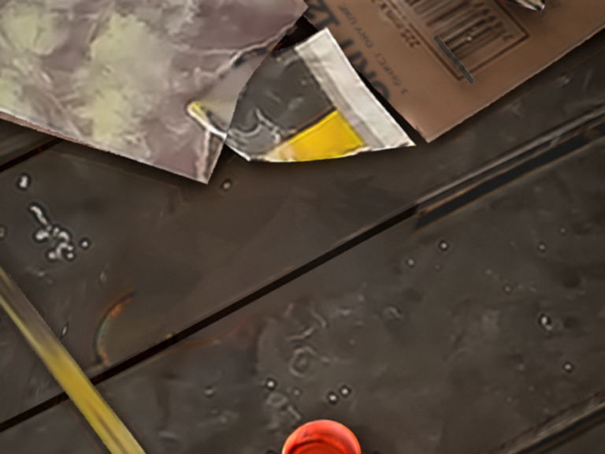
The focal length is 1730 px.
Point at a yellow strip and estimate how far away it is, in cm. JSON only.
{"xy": [42, 347], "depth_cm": 69.2}
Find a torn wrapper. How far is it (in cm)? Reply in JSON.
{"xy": [321, 119], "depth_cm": 73.6}
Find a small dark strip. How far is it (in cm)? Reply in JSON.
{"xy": [454, 58], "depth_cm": 74.6}
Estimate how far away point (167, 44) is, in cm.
74.5
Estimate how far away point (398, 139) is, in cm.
72.9
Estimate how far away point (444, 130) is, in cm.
73.5
